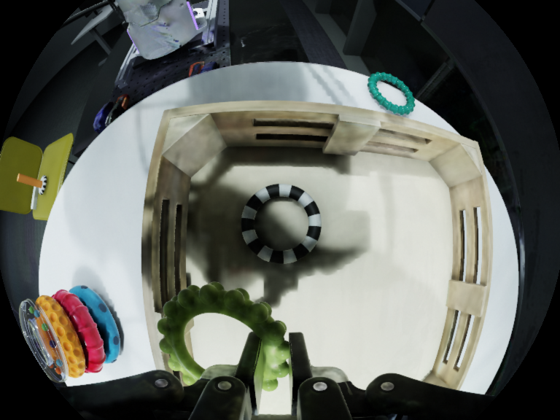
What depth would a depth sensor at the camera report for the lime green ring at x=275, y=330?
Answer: approximately 7.2 centimetres
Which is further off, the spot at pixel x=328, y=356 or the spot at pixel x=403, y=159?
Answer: the spot at pixel x=403, y=159
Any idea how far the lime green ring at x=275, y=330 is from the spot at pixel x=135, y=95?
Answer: approximately 46.4 centimetres
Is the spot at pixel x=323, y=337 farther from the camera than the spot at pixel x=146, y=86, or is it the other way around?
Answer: the spot at pixel x=146, y=86
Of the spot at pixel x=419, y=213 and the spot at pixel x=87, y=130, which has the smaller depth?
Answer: the spot at pixel x=419, y=213
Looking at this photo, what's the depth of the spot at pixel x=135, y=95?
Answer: approximately 28.2 centimetres
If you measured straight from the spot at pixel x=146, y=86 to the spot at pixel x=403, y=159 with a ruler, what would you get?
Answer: approximately 46.2 centimetres
